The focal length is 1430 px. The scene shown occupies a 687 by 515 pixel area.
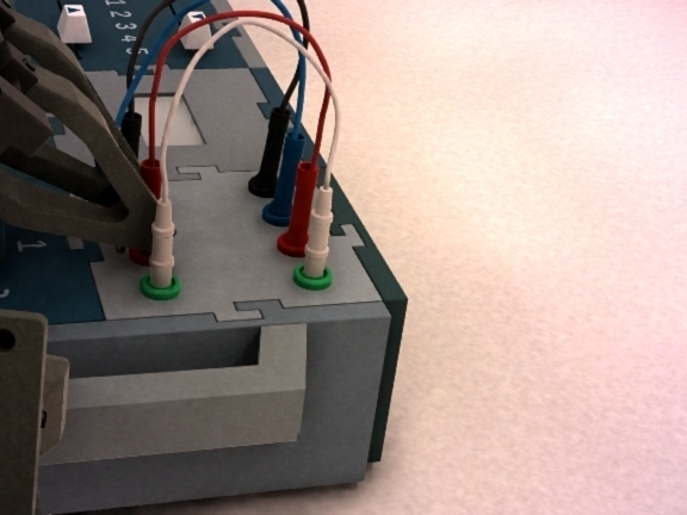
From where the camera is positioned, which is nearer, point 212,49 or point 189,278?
point 189,278

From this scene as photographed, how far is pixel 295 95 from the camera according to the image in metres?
0.842

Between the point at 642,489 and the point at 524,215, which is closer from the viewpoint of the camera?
the point at 642,489

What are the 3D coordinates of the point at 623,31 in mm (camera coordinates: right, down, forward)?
(193, -156, 995)

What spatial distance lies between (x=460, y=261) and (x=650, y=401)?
0.413 feet

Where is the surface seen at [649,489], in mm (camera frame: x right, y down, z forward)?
(121, 92, 568)

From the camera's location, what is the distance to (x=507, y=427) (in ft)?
1.940

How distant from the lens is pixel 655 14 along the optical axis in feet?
3.382

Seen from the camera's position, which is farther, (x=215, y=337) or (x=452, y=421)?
(x=452, y=421)

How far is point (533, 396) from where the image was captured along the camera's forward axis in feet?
2.008

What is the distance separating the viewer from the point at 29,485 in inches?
13.68

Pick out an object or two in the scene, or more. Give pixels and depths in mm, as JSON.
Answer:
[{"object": "blue plug", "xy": [297, 148], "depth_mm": 537}, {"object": "black wire", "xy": [161, 7], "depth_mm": 531}, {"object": "blue wire", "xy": [158, 42], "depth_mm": 527}, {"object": "white plug", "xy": [315, 256], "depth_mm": 508}, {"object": "red plug", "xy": [305, 192], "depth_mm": 520}, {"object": "red wire", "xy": [153, 148], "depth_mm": 498}]

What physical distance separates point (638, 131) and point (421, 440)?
0.348m

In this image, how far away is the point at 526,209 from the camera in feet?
2.480

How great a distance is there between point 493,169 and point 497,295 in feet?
0.426

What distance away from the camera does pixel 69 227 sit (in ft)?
1.557

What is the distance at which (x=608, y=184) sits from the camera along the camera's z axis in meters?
0.792

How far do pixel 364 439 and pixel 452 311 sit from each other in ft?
0.470
